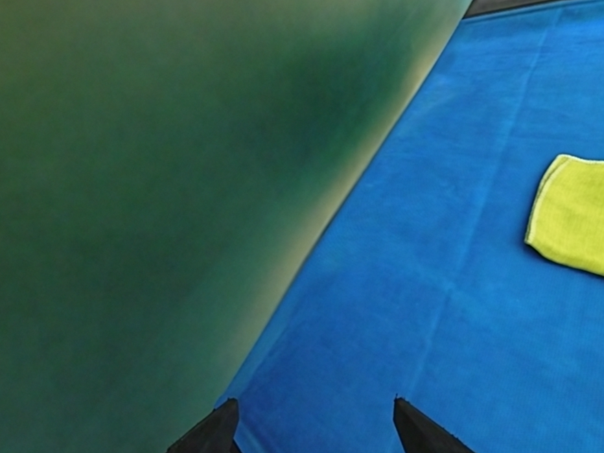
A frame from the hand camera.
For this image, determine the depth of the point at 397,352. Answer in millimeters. The point at 397,352 sits about 250 mm away.
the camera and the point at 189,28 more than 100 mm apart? yes
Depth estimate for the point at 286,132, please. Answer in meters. 0.264 m or so.
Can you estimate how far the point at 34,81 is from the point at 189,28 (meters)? Approximately 0.101 m.
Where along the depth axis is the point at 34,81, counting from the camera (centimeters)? It's about 12.8 cm away.
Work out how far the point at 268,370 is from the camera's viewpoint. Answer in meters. 0.300 m from the camera.
